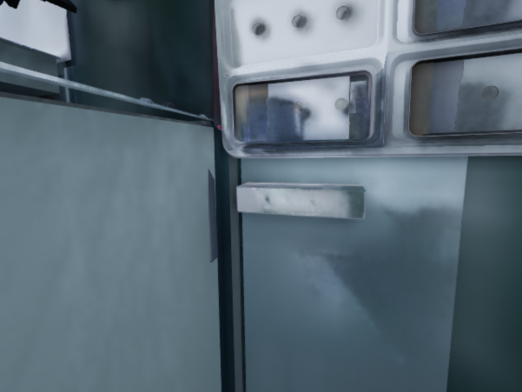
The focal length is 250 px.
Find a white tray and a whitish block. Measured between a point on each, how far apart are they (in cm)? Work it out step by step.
White tray: pixel (288, 21), depth ~ 29.1 cm
Whitish block: pixel (331, 207), depth ~ 29.0 cm
Difference across the image ~ 22.4 cm
Depth difference = 29.1 - 29.0 = 0.1 cm
Distance = sqrt(difference across the image**2 + depth difference**2) = sqrt(22.4**2 + 0.1**2) = 22.4 cm
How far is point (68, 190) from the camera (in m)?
0.177
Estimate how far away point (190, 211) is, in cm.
31.8
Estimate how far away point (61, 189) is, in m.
0.173
